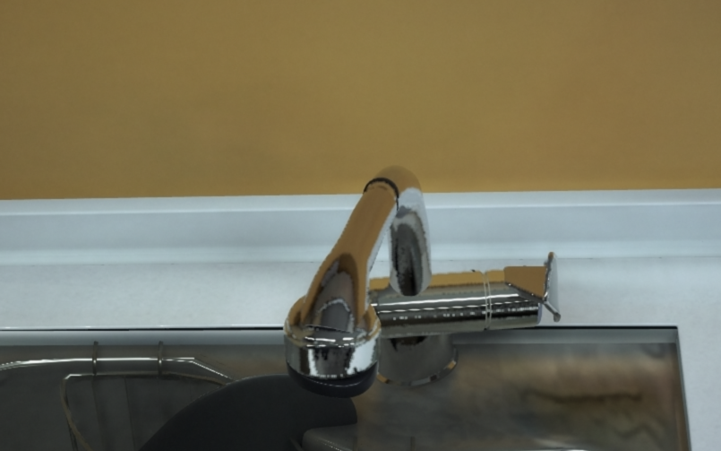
the faucet @ <401, 361> distance from lens: 2.31 m
distance from camera to pixel <202, 152>: 2.38 m
pixel <271, 202> z-depth: 2.38 m
distance camera to pixel <655, 304>: 2.36 m
depth to pixel <210, 167>: 2.38 m
